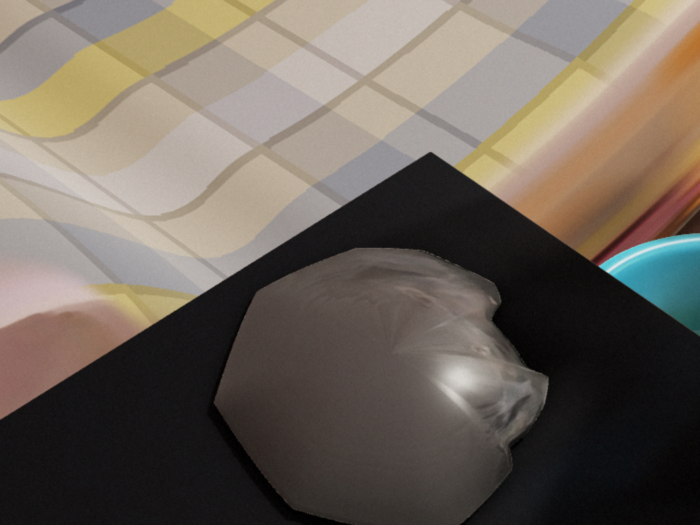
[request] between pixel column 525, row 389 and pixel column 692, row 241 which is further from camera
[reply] Pixel column 692, row 241.
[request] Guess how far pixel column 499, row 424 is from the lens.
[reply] 771 millimeters.
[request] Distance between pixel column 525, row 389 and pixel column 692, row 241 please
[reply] 656 millimeters.
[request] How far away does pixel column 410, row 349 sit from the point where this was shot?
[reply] 777 millimeters.
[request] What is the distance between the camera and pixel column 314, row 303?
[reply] 816 millimeters.
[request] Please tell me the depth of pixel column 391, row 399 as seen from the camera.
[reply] 755 millimeters.
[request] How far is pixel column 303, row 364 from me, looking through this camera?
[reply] 775 millimeters.
